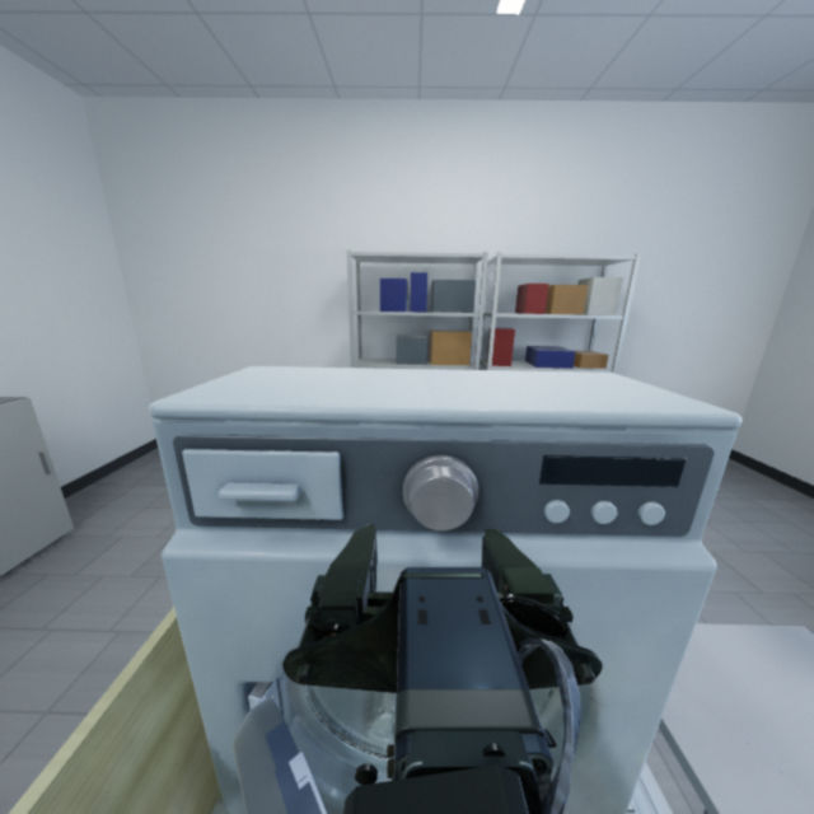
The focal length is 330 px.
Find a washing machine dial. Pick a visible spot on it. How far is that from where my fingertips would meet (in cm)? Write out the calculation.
Where the fingertips would meet: at (428, 539), depth ≈ 16.9 cm
Washing machine dial: at (441, 490), depth ≈ 19.4 cm
Forward = object depth − fingertip depth = 19.4 − 16.9 = 2.5 cm
Right of the fingertips ≈ 1.0 cm
Down from the fingertips ≈ -1.9 cm
Total distance = √(forward² + right² + down²) = √(2.5² + 1.0² + (-1.9)²) = 3.3 cm
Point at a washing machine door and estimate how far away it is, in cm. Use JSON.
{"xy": [281, 785], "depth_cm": 14.6}
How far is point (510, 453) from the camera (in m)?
0.208
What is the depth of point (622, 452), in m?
0.207
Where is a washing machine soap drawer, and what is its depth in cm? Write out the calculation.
Position in the image: (314, 487)
Edges: (188, 483), (340, 486)
Apparent span = √((340 − 188)² + (486 − 483)²) = 152 px
Actual span ≈ 10.0 cm
Depth = focal length × actual span ÷ apparent span = 330 × 10.0 ÷ 152 = 21.7 cm
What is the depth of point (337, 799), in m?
0.298
